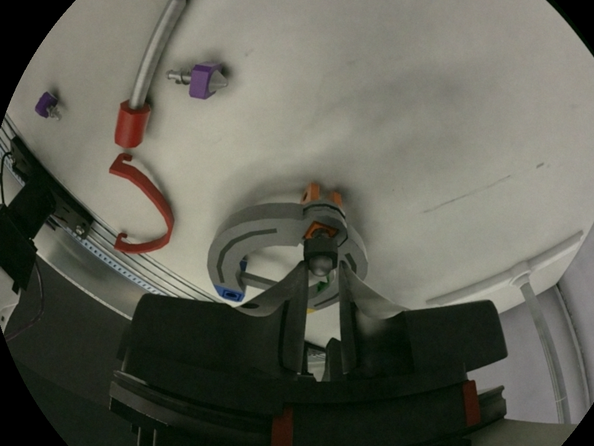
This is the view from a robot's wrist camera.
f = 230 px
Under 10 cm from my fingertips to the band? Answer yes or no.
no
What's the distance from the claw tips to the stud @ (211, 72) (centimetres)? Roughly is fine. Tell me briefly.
Measured from the fingertips, the stud @ (211, 72) is 13 cm away.
